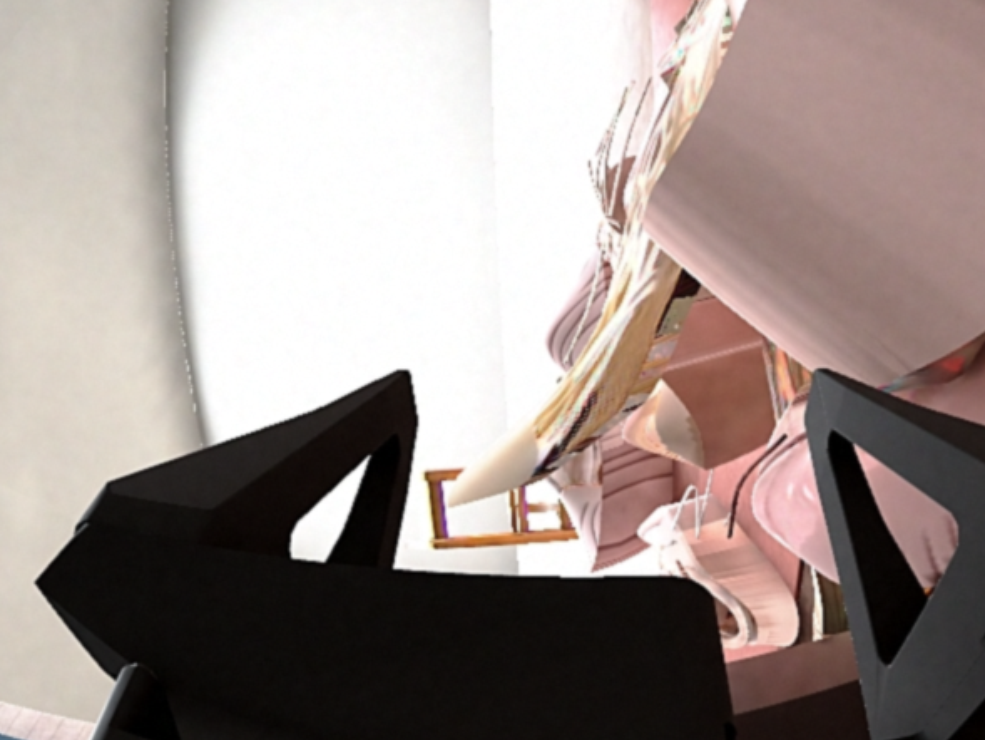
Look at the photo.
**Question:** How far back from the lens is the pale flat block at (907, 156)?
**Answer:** Its depth is about 8.3 in.

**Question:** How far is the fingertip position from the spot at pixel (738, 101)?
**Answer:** Close to 6.4 in.

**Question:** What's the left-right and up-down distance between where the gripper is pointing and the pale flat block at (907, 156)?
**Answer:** 4.2 in right and 1.1 in up, then it's aligned.

